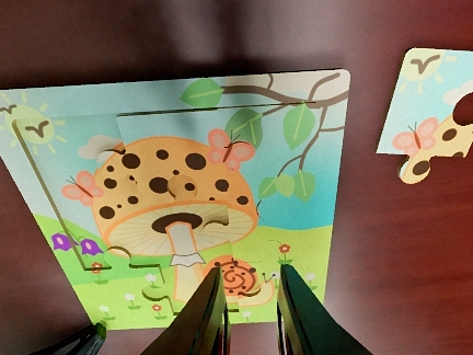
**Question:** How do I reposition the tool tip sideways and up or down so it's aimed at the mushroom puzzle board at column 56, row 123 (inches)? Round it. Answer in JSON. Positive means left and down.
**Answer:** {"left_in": 3, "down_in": -2}

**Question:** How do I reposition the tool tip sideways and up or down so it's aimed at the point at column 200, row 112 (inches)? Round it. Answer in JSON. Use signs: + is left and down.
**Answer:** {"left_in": 1, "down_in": -2}

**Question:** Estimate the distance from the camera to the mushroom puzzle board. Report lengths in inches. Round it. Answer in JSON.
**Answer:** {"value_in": 5}

